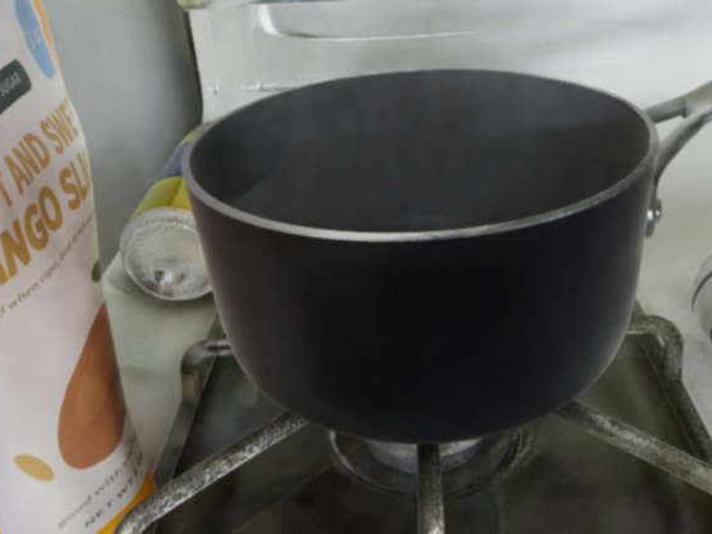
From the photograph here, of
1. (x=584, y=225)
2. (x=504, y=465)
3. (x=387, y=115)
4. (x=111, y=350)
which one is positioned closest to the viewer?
(x=584, y=225)

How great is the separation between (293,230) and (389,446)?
13.0cm

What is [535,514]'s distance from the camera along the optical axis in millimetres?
283

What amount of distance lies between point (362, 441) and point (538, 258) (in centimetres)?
15.4

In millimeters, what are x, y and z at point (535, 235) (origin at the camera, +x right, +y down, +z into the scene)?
(49, -9, 200)

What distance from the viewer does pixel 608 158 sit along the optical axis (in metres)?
0.29

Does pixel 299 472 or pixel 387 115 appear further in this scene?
pixel 387 115

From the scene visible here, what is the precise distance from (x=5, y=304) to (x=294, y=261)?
75 mm

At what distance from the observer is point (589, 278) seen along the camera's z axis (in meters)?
0.22

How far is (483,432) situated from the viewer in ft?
0.78

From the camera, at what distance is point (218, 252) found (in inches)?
9.35

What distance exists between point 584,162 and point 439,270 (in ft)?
0.45

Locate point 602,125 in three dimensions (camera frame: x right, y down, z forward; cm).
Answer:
(9.8, -5.6, 29.1)

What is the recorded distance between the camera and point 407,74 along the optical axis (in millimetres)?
337

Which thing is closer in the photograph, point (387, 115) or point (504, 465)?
point (504, 465)

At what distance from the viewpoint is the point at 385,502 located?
29.6cm

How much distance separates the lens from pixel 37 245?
21.0 centimetres
